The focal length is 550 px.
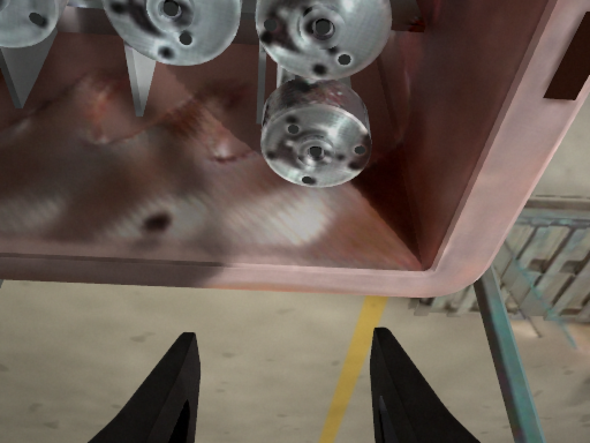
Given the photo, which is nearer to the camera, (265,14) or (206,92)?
(265,14)

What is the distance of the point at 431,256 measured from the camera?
17.6 centimetres

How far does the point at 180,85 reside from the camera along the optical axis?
0.747ft

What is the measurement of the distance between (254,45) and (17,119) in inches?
4.10

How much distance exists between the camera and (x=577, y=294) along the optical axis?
186.7 cm

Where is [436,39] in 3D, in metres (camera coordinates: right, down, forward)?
(0.045, -0.058, 0.176)

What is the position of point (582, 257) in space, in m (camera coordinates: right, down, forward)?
(0.896, 0.113, 1.711)

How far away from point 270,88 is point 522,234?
5.109 ft

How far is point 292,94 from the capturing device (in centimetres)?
17.1

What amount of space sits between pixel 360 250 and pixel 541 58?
3.29 inches

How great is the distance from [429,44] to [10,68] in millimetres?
149

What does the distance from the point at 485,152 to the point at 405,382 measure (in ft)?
0.216

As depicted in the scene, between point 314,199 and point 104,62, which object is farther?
point 104,62

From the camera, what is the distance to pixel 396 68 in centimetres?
22.2

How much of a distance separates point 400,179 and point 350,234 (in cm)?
3.4

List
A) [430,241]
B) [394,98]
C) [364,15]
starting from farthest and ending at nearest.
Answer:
[394,98], [430,241], [364,15]

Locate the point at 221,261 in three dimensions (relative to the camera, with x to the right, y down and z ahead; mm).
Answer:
(-23, 13, 174)

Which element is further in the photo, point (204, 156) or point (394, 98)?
point (394, 98)

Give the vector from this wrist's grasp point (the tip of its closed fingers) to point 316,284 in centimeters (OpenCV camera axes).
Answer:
(1.0, -0.9, 5.1)

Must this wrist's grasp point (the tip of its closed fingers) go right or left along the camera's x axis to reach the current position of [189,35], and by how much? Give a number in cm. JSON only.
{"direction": "left", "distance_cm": 2.6}

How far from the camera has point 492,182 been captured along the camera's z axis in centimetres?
14.6

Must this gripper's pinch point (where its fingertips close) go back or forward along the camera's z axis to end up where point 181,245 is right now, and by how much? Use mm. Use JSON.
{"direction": "forward", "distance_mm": 46}

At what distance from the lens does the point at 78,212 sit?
0.598ft

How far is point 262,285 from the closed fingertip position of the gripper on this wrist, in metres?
0.053

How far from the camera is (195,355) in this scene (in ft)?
0.419

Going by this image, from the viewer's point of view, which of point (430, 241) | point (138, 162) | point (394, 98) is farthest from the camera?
point (394, 98)

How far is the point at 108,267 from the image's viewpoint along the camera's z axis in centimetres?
17.4
